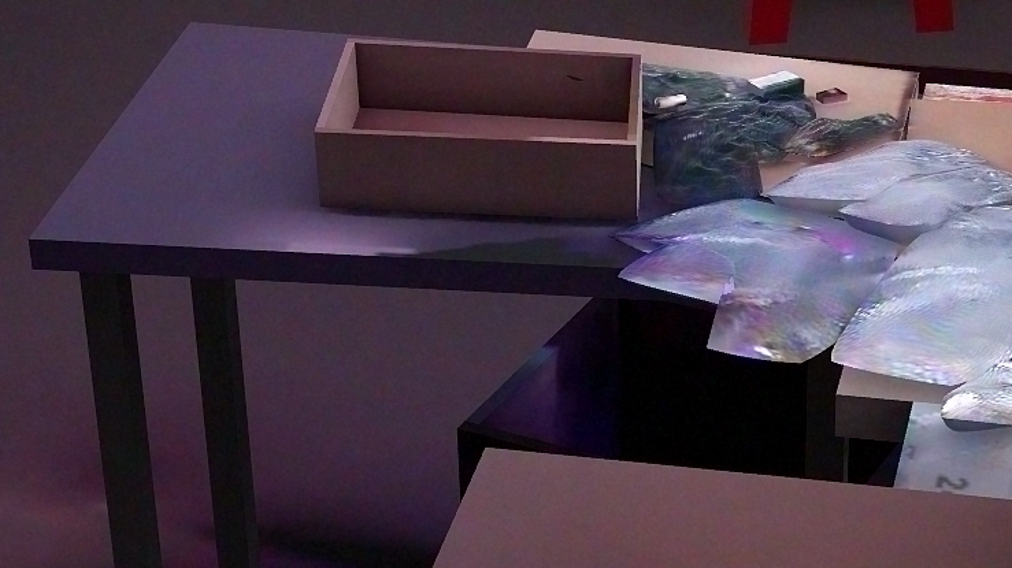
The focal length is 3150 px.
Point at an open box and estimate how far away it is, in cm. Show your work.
Position in the image: (470, 123)
Edges: (317, 122), (642, 135)
Size in pixels = sqrt((642 - 317)^2 + (135 - 122)^2) = 325 px
True size ≈ 29.4 cm
Distance = focal length * true size / size in pixels = 3150 * 29.4 / 325 = 285.0 cm
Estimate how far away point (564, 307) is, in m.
4.242
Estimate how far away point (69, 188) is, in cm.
287.5
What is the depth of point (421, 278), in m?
2.776
